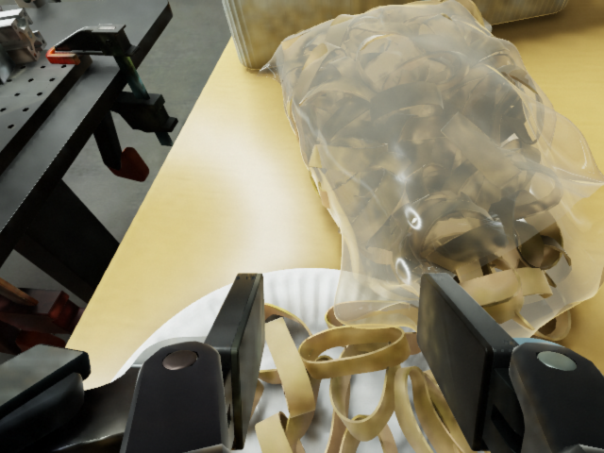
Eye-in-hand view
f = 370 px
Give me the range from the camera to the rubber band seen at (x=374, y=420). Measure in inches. 6.2
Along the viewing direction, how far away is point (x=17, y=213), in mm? 295
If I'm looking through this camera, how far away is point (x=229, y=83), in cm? 37.7
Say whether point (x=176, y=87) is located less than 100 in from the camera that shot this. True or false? True.
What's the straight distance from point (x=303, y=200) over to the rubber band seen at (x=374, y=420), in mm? 159
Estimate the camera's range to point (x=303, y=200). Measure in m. 0.275
